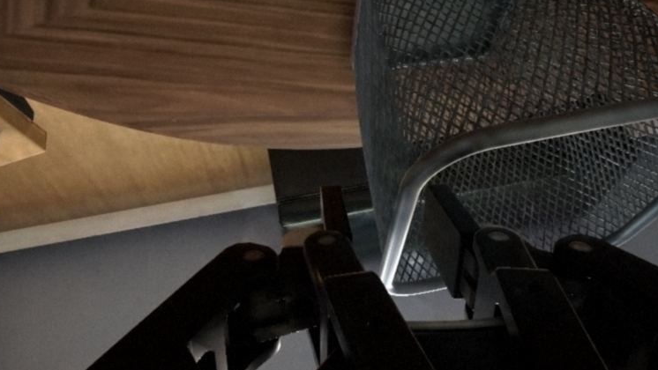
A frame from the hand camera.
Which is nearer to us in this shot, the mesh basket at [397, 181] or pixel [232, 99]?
The mesh basket at [397, 181], I think.
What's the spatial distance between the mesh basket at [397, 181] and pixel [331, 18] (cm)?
Close to 10.1 centimeters.
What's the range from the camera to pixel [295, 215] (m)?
About 1.525 meters from the camera.
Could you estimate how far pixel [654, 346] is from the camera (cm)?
Somewhere near 10.7 centimeters.
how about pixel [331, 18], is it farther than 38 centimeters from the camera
nope
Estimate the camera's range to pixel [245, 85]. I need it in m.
Pixel [245, 85] sits about 0.238 meters away.
